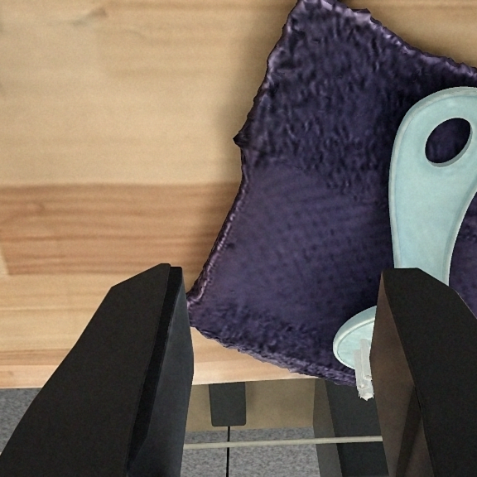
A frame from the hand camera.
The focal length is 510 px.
the light blue brush located at (x=420, y=243) separation from fingertips - 7 cm
point (x=457, y=67) sideways correction - 4 cm to the right
point (x=342, y=379) lateral displacement from the gripper axis - 2 cm to the right
